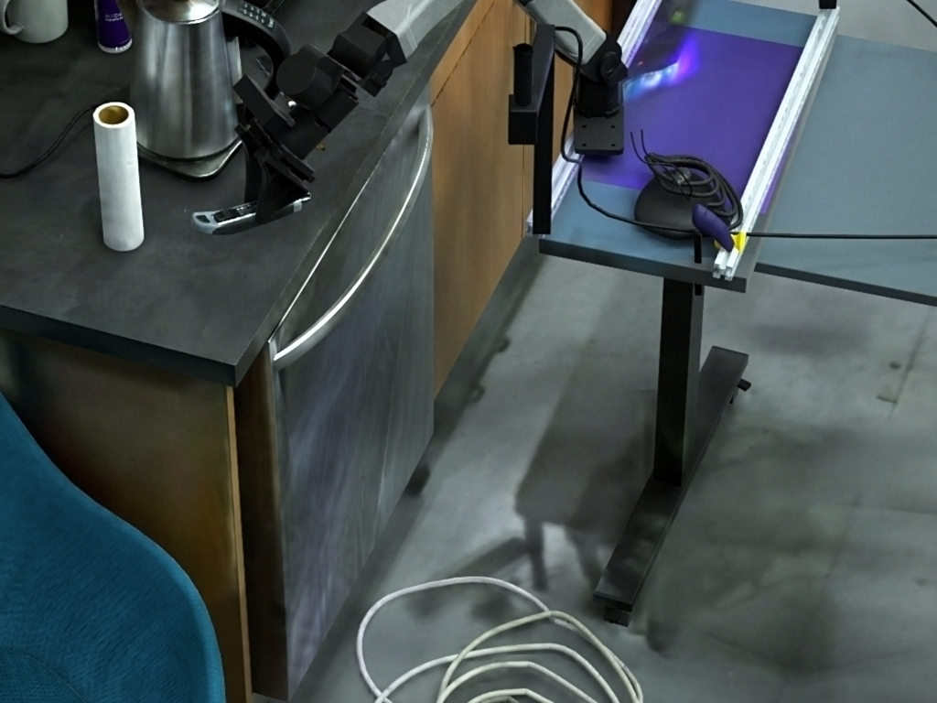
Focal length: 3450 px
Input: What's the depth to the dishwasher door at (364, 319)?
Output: 16ft.
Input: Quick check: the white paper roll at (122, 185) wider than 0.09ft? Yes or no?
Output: Yes.
